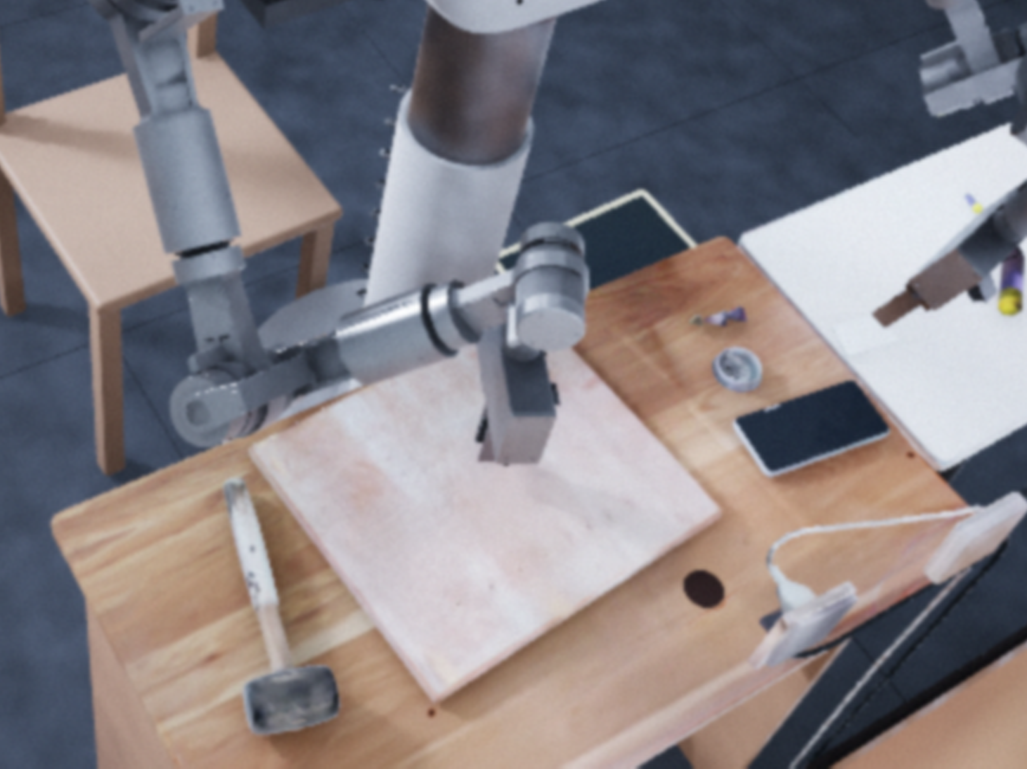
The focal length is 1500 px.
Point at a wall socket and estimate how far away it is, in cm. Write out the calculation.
Pixel: (798, 625)
Edges: (752, 652), (858, 600)
Apparent size = sqrt((858 - 752)^2 + (652 - 600)^2) = 118 px
Physical size: about 11.0 cm
Distance = focal length * physical size / apparent size = 1500 * 11.0 / 118 = 139.8 cm
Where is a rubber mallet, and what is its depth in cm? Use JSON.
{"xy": [273, 706], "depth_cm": 136.5}
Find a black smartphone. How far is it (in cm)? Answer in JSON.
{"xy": [779, 434], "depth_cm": 168.2}
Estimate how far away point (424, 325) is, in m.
1.34
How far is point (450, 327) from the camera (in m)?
1.33
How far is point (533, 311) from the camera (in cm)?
126.1
